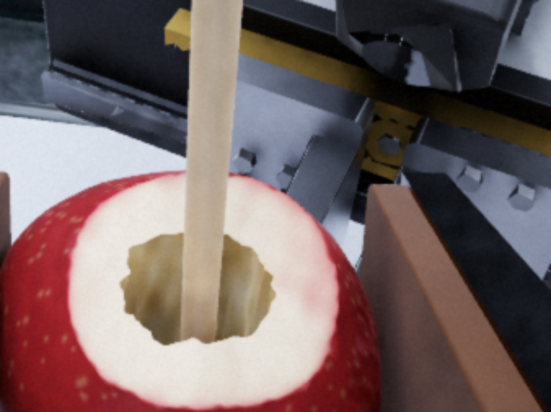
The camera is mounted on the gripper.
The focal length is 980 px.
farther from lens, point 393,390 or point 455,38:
Point 455,38
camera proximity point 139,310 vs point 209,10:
Point 209,10
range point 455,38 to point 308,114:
29 mm
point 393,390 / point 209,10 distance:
33 mm
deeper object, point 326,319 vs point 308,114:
Point 308,114
